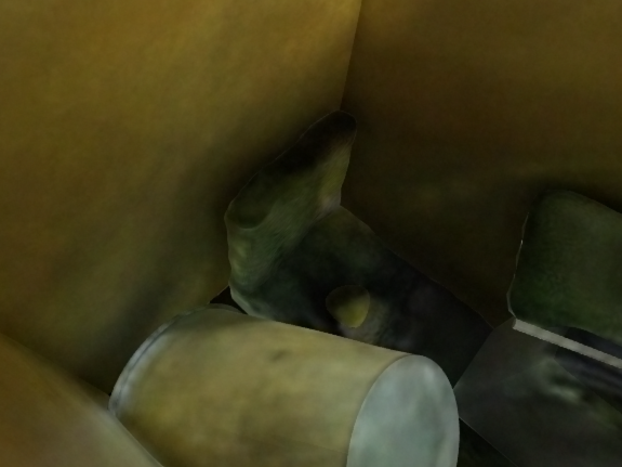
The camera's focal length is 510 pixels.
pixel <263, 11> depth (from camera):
0.15 m.
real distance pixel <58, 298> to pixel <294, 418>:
0.09 m.
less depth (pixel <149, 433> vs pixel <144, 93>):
Pixel <144, 93>.
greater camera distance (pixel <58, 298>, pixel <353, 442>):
Pixel <58, 298>.
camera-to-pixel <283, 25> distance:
0.16 m.
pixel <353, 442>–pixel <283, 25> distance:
0.13 m.
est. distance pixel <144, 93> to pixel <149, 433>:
0.13 m.
